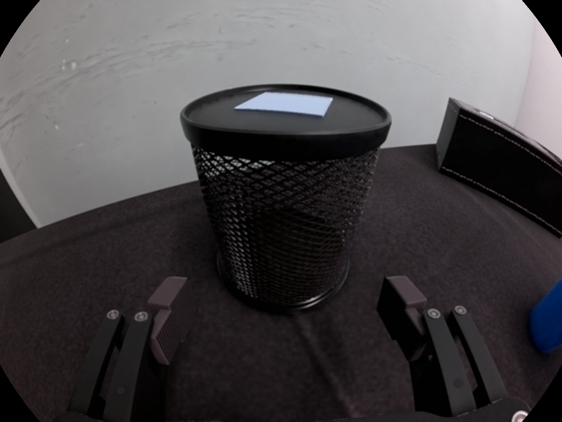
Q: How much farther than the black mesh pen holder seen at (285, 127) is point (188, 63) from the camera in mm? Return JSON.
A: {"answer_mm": 269}
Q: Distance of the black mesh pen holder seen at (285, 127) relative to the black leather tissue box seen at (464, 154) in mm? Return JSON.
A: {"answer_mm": 275}
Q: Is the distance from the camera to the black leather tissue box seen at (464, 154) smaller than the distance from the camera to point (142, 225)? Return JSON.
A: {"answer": false}
